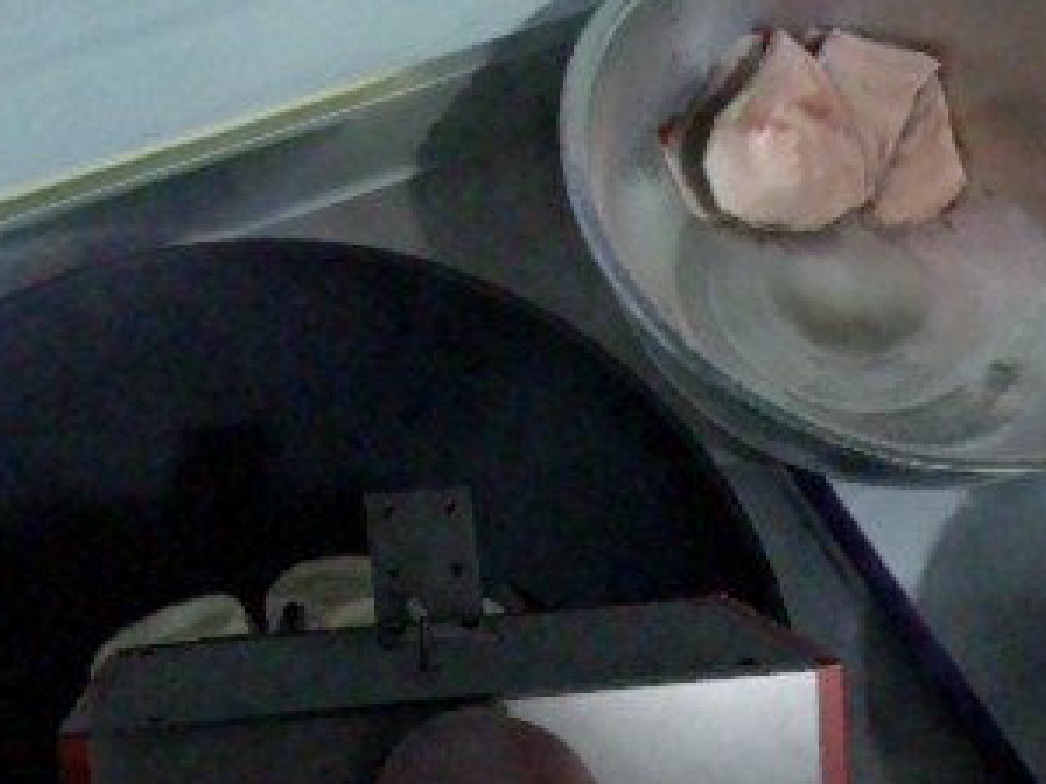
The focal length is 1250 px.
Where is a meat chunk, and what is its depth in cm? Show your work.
Position in the image: (750, 169)
Edges: (744, 88), (815, 230)
Apparent size = √((815 − 744)² + (230 − 88)²) = 159 px
True size ≈ 7.8 cm
Distance = focal length × true size ÷ apparent size = 1250 × 7.8 ÷ 159 = 61.3 cm
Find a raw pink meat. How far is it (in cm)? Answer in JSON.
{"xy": [935, 169], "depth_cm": 63.0}
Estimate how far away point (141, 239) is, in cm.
63.6
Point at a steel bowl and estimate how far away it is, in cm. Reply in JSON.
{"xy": [914, 372], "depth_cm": 59.1}
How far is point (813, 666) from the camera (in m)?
0.26
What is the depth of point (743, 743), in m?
0.26
